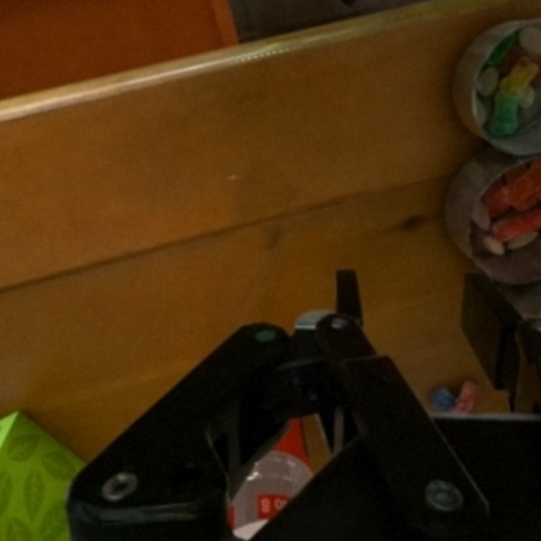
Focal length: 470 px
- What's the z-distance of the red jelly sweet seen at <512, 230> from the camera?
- ~25.3 centimeters
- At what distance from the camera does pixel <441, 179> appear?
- ~24.5 centimeters
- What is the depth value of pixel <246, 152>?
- ~23.1 centimeters
